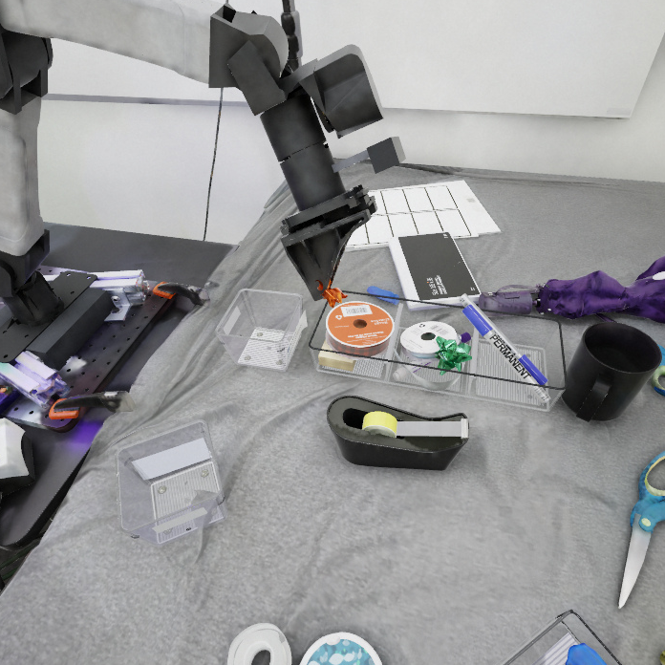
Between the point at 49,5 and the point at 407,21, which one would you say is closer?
the point at 49,5

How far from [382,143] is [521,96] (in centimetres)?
70.1

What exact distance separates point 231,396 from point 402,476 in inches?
10.31

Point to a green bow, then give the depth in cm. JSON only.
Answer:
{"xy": [447, 353], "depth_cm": 57.4}

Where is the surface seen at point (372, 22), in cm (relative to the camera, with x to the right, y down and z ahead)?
(8.3, -64.2, 91.7)

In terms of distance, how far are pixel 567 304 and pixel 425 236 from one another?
0.288m

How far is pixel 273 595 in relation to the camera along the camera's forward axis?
1.435 feet

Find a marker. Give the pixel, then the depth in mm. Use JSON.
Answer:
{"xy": [509, 356], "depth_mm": 585}

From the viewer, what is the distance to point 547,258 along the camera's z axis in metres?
0.797

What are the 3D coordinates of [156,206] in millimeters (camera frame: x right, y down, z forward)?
(-571, -406, 1437)

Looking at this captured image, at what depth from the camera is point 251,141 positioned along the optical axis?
1183mm

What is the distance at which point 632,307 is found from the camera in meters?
0.662

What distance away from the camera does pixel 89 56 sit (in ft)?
3.766

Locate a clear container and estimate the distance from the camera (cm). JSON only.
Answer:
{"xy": [257, 334], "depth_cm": 69.3}

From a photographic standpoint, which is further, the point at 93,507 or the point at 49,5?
the point at 93,507

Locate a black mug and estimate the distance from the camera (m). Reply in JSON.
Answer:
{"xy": [602, 382], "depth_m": 0.484}

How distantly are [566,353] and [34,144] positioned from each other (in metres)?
0.733

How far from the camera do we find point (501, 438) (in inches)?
21.47

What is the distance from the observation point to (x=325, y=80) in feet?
1.383

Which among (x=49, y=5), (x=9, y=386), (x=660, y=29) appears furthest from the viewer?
(x=660, y=29)

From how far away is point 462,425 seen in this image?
0.484m
